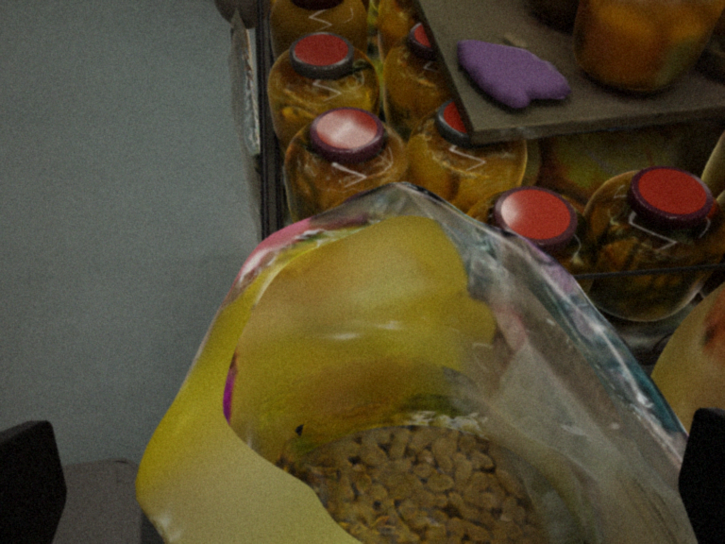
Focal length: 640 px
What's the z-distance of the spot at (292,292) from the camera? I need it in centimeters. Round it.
33cm from the camera.
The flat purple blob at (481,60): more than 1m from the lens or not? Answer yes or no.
no
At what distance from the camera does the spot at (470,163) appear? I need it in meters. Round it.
About 0.63m from the camera.
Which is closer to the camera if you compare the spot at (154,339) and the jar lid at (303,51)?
The jar lid at (303,51) is nearer the lens.
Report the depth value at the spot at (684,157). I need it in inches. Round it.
Close to 32in.
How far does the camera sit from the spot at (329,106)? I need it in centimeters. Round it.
About 70cm.
